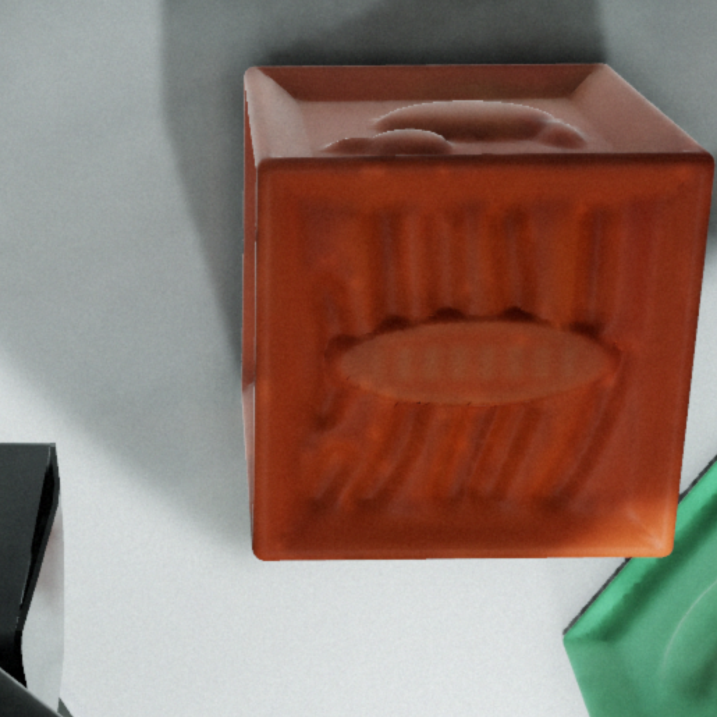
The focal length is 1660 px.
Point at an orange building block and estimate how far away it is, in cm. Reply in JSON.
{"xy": [432, 401], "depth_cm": 20.6}
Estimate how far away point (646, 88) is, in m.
0.244
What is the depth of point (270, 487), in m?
0.209
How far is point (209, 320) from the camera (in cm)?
26.0
